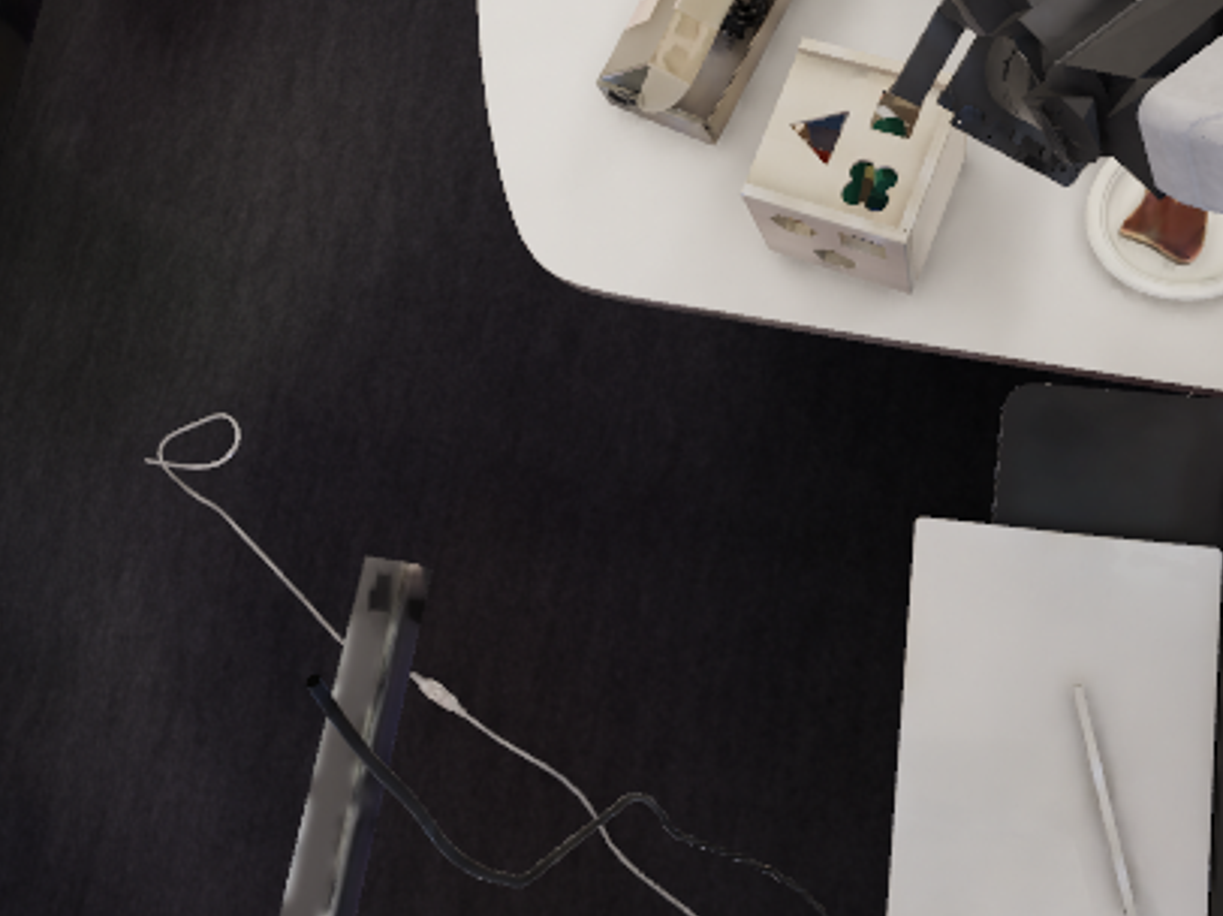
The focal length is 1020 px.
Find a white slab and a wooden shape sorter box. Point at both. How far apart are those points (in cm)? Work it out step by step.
White slab: pixel (1004, 700), depth ≈ 69.0 cm
Wooden shape sorter box: pixel (823, 70), depth ≈ 83.1 cm
Gap in the image plane ≈ 47.9 cm
Depth gap = 83.1 - 69.0 = 14.1 cm
Straight-line distance = √(gap in the image plane² + depth gap²) = √(47.9² + 14.1²) = 49.9 cm
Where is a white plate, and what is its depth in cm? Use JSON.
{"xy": [1107, 200], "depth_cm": 87.1}
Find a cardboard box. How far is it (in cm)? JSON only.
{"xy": [688, 52], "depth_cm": 87.6}
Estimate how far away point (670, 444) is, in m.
1.73
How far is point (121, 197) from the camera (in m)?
2.12
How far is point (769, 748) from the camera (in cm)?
159.6
